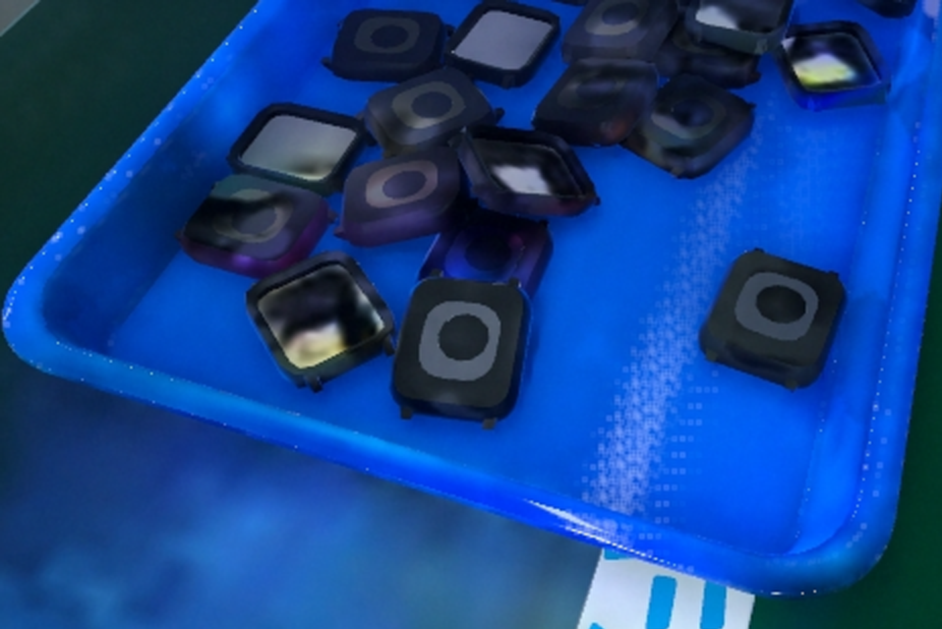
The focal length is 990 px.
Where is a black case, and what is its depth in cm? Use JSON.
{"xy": [619, 100], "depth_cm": 33.8}
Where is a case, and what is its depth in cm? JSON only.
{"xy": [755, 320], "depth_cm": 28.7}
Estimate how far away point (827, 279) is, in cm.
29.6
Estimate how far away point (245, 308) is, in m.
0.31
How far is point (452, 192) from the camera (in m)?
0.31
